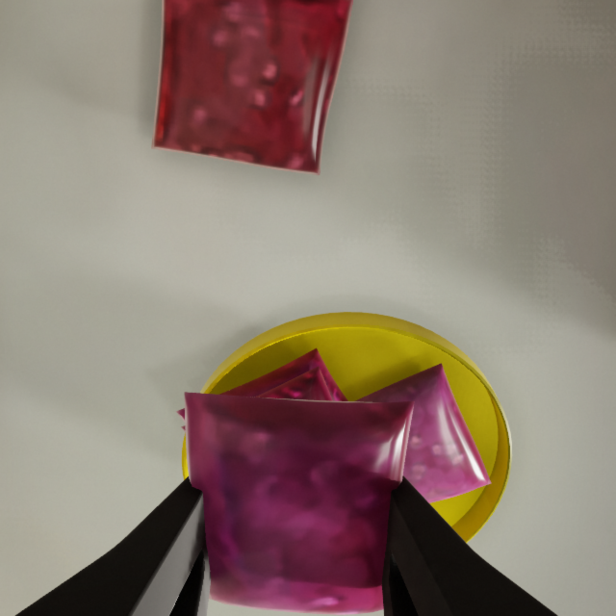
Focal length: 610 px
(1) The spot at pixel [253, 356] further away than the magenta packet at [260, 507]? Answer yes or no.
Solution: yes
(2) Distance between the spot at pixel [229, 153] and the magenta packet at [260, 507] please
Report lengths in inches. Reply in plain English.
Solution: A straight line from the spot at pixel [229, 153] to the magenta packet at [260, 507] would be 4.0 inches long.
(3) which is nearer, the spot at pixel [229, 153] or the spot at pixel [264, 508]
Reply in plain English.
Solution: Between the spot at pixel [229, 153] and the spot at pixel [264, 508], the one that comes first in depth is the spot at pixel [264, 508].
